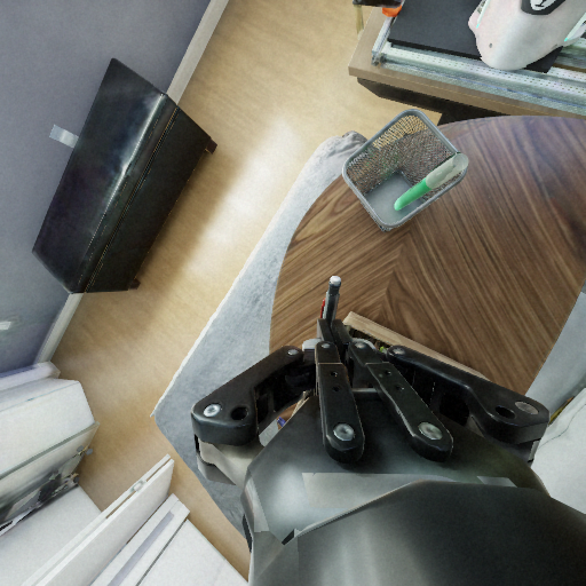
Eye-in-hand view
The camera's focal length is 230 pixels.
What is the length of the bench seen at <145, 163> at its widest or tallest, whichever is longer? Report lengths in centimetres. Format: JSON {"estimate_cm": 119.7}
What's the depth of the green highlighter seen at <418, 191> in this frame? Report lengths in centimetres. Format: JSON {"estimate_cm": 27.9}
